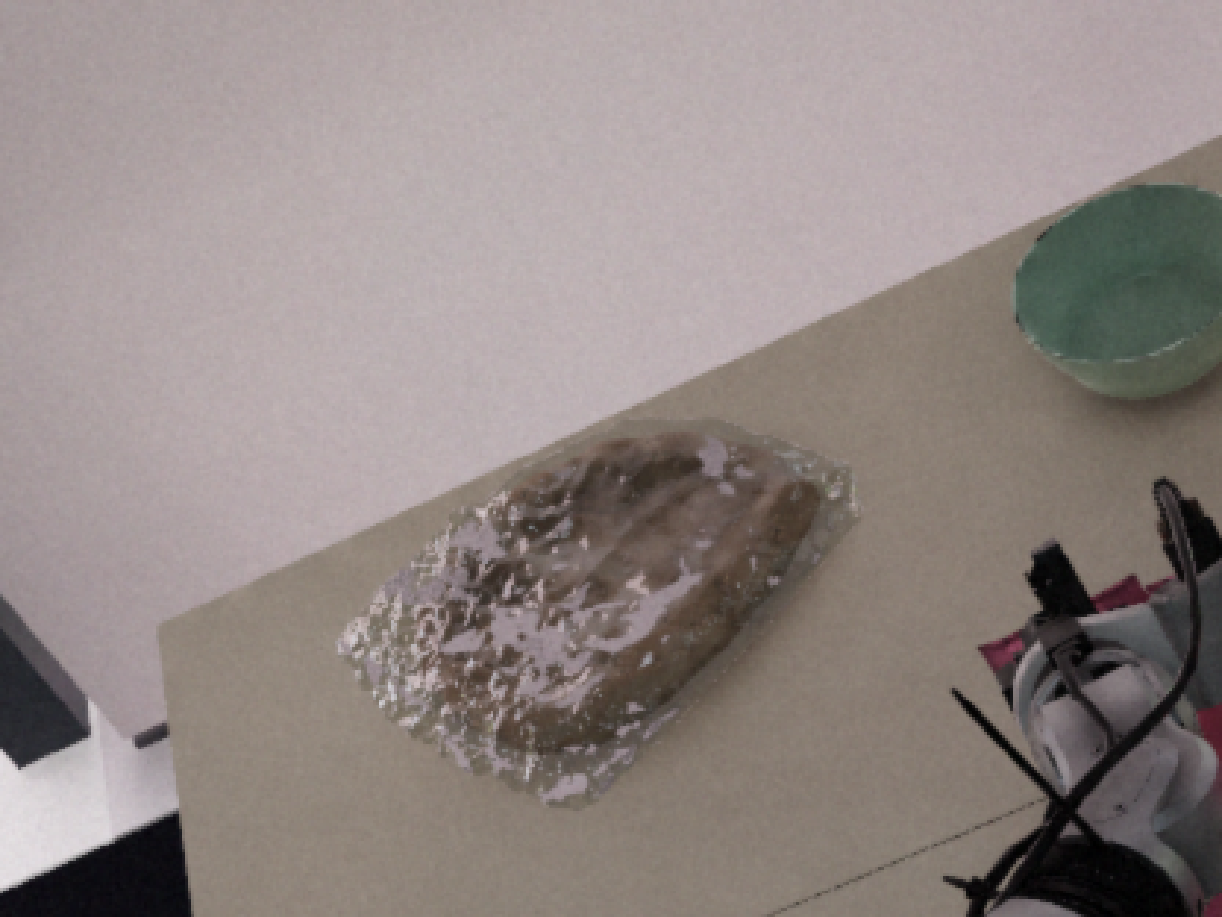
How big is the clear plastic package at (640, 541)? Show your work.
Physical size ≈ 25.3 cm
Opposite edges: (436, 746), (750, 432)
Size in the image = √((750 - 436)² + (746 - 432)²) = 444 px
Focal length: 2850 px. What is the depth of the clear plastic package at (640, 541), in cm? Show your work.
Distance from the camera = focal length × physical size / size in the image = 2850 × 25.3 / 444 = 162.4 cm
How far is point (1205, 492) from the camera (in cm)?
151.9
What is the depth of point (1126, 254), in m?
1.62
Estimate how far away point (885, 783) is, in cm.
148.6
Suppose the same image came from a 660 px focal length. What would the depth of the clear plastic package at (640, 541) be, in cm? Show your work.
Distance from the camera = focal length × physical size / size in the image = 660 × 25.3 / 444 = 37.6 cm
